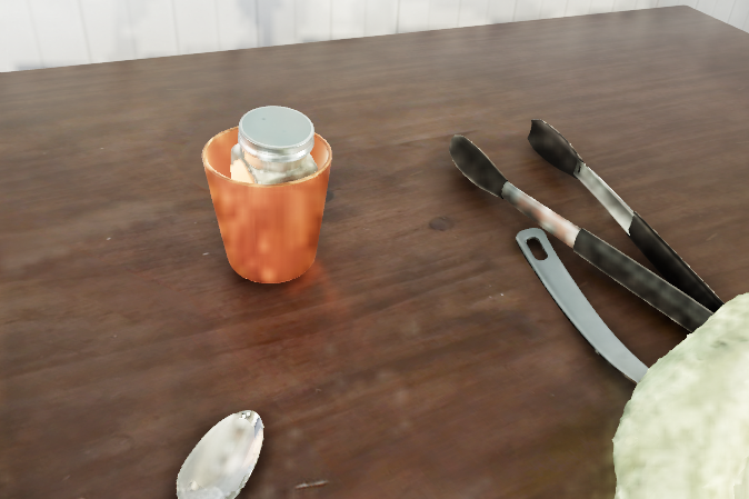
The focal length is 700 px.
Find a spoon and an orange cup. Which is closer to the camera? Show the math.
Spoon: pixel (236, 450), depth ~ 34.3 cm
Orange cup: pixel (286, 247), depth ~ 43.0 cm
Depths: 34.3 < 43.0
Answer: spoon
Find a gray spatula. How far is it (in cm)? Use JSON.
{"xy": [553, 272], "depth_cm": 48.7}
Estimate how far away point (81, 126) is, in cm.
59.4
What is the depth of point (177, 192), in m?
0.53
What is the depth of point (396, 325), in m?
0.43
